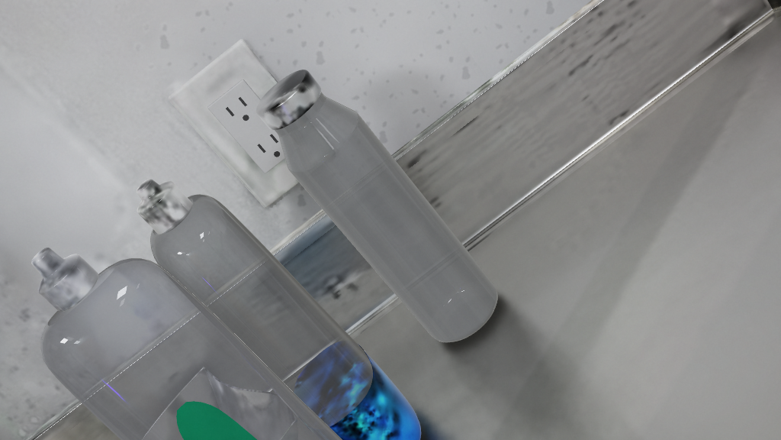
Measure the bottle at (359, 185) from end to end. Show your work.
Real span ≈ 22.4 cm
Endpoints: (275, 84), (479, 329)
Span in the image = √((479 - 275)² + (329 - 84)²) = 319 px
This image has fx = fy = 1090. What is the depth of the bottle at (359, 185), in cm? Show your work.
Depth = focal length · real span / span in the image = 1090 · 22.4 / 319 = 76.5 cm
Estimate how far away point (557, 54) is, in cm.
83.4
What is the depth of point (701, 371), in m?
0.614
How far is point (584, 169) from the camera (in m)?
0.856
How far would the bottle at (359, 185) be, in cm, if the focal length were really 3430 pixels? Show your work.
Depth = focal length · real span / span in the image = 3430 · 22.4 / 319 = 240.9 cm
